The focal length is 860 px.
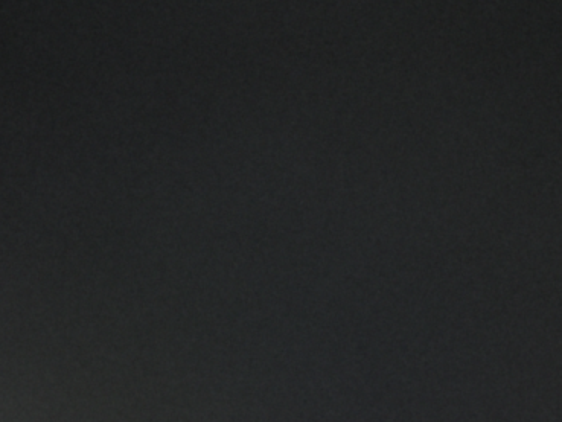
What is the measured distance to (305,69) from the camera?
1.312 metres

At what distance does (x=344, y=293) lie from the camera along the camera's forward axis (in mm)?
1491

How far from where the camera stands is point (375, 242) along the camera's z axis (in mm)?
1398

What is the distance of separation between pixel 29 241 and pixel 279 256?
2.375 ft

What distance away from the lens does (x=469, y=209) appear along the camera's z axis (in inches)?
49.81

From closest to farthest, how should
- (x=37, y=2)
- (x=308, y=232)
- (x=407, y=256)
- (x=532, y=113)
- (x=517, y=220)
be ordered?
(x=532, y=113)
(x=517, y=220)
(x=407, y=256)
(x=308, y=232)
(x=37, y=2)

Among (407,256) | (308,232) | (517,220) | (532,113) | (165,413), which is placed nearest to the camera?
(532,113)

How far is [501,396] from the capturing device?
1403mm

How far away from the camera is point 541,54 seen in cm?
109.4

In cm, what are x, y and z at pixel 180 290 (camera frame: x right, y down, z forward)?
(-20.6, 16.2, 175.0)

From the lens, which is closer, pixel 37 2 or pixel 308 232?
pixel 308 232

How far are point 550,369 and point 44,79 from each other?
3.498ft

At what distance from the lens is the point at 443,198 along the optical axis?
50.47 inches

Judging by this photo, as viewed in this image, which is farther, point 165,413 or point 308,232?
point 165,413

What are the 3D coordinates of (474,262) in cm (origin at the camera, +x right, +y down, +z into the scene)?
(29.6, 7.9, 130.6)

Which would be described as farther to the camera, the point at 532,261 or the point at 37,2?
the point at 37,2

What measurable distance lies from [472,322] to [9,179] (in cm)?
108.1

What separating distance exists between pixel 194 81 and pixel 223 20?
0.137 m

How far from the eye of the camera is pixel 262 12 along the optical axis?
51.44 inches

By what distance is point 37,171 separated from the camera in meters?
1.828

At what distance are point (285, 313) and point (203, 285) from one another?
195 millimetres

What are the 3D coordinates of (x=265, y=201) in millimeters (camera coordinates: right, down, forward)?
(-26, -16, 1493)

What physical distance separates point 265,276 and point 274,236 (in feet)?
0.328
